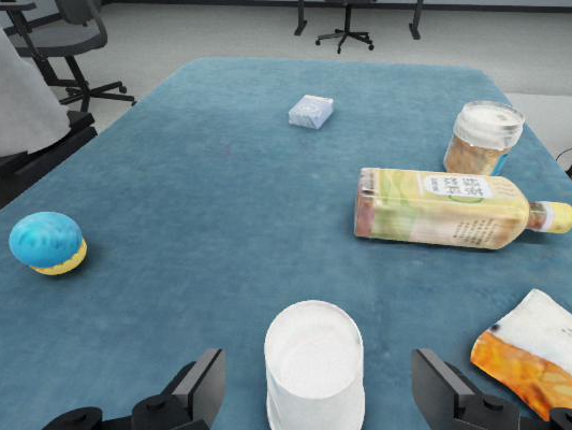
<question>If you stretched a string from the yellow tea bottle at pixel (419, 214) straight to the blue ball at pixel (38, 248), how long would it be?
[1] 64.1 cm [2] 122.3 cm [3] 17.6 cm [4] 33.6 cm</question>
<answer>4</answer>
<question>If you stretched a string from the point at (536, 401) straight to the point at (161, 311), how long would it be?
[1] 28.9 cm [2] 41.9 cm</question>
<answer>1</answer>
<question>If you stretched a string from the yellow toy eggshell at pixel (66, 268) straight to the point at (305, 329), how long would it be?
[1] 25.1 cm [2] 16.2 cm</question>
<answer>1</answer>
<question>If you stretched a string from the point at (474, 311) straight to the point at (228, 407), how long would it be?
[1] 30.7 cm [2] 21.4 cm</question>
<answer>2</answer>
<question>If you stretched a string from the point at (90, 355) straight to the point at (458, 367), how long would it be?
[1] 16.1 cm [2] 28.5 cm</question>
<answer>2</answer>
